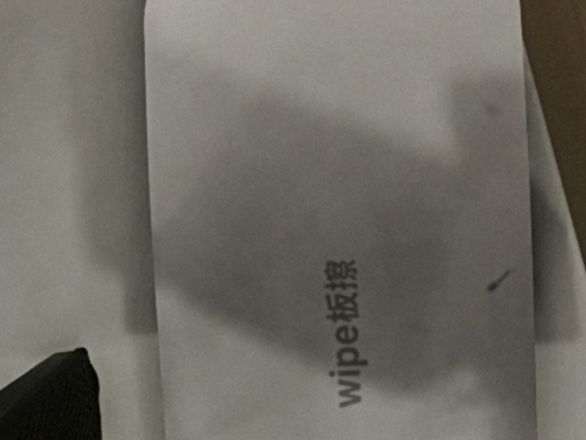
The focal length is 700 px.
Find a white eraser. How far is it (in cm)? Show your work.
Pixel: (379, 76)
Endpoints: (156, 312), (533, 296)
Apparent size = √((533 − 156)² + (312 − 296)²) = 377 px
Real size ≈ 5.9 cm
Depth = focal length × real size / apparent size = 700 × 5.9 / 377 = 11.0 cm
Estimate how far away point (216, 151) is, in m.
0.11
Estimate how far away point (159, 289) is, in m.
0.11
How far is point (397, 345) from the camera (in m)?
0.11
